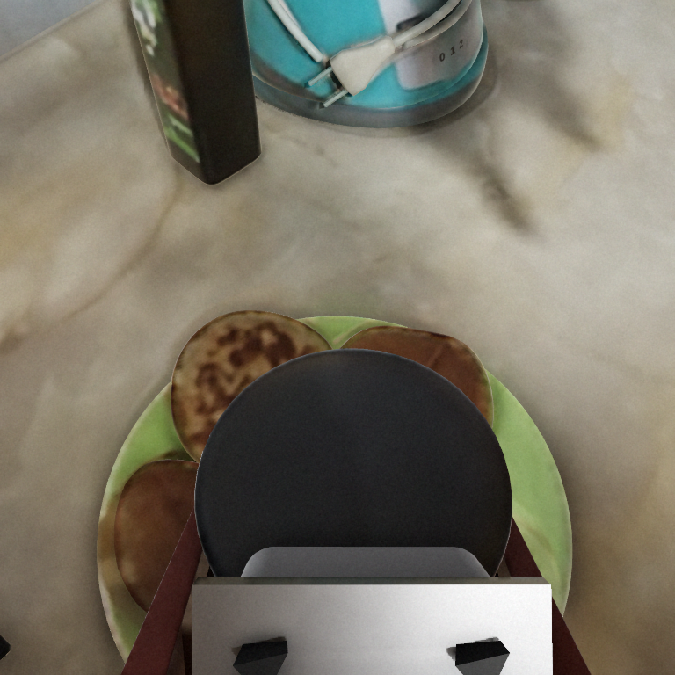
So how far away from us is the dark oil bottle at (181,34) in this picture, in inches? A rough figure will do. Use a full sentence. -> In this image, the depth of the dark oil bottle at (181,34) is roughly 13 inches.
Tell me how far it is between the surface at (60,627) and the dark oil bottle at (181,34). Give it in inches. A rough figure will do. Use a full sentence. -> Taking depth into account, the surface at (60,627) and the dark oil bottle at (181,34) are 11 inches apart.
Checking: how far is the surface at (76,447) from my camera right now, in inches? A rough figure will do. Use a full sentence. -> The z-distance from the camera to the surface at (76,447) is 13 inches.
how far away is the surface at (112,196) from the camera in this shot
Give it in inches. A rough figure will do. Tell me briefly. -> The depth at the surface at (112,196) is 17 inches.
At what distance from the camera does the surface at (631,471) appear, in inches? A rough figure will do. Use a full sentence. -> The distance between the lens and the surface at (631,471) is 13 inches.
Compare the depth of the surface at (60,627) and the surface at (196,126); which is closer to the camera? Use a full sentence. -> Comparing the surface at (60,627) with the surface at (196,126), the nearer to the camera is the surface at (60,627).
